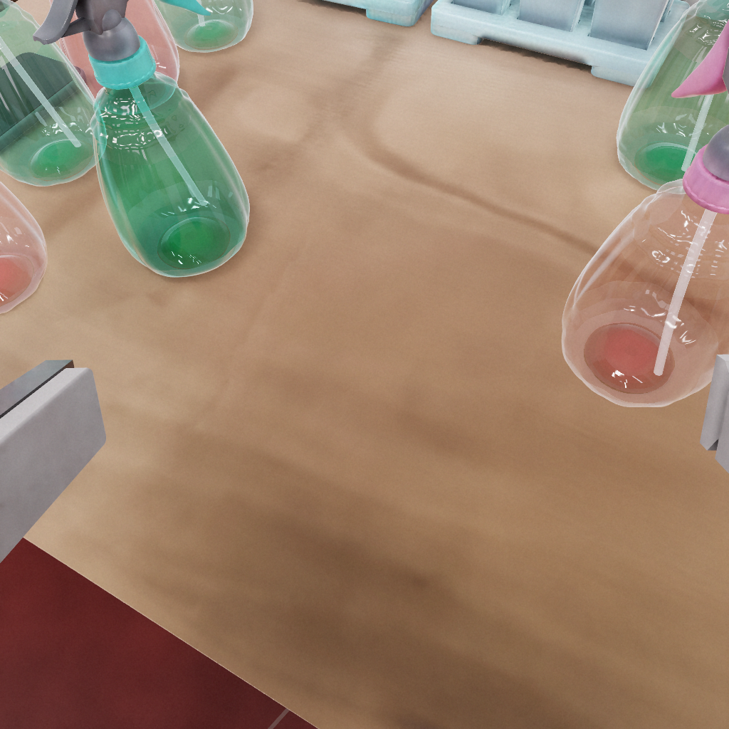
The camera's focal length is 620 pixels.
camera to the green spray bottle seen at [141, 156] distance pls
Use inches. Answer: 13.3 inches.
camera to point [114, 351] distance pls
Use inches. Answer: 15.3 inches.
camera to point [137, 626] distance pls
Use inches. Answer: 39.9 inches.
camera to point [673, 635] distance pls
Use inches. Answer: 11.2 inches.
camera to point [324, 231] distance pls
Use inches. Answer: 17.2 inches.
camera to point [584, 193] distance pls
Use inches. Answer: 17.5 inches.
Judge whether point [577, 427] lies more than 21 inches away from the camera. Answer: No.
